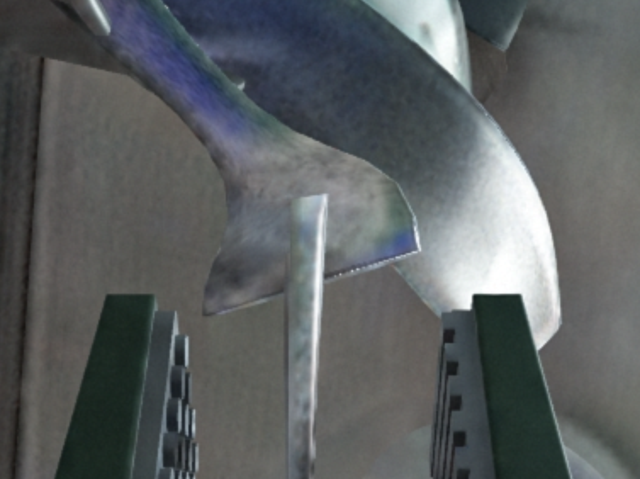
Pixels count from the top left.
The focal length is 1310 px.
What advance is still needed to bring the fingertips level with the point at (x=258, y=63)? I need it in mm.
Approx. 61 millimetres
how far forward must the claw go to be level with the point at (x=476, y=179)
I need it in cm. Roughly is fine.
Approx. 6 centimetres
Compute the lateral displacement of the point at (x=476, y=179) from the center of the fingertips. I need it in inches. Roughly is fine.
Right 1 inch
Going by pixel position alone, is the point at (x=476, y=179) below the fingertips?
No
